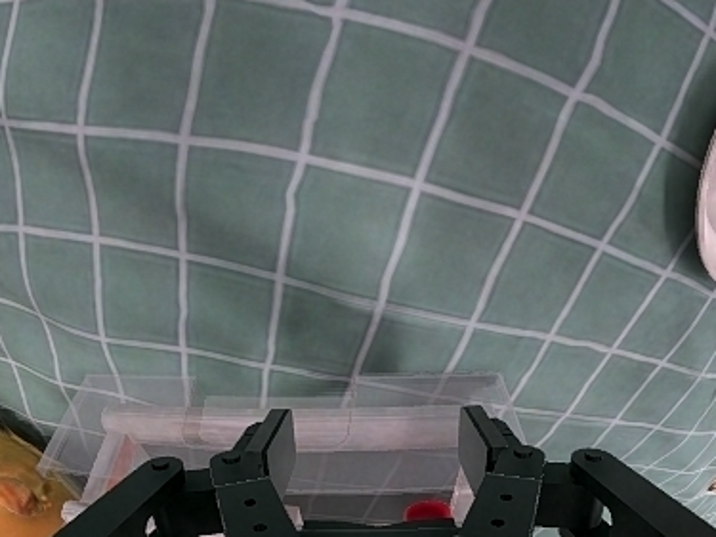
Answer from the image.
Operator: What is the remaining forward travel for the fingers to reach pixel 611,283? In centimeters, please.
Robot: 2.2 cm.
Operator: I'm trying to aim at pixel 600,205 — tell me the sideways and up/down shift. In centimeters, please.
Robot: Right by 8.2 cm; up by 8.3 cm.
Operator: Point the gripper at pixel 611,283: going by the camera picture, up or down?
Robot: Up.
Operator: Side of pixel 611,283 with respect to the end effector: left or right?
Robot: Right.
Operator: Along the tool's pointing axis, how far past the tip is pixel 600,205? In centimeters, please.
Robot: 0.5 cm.
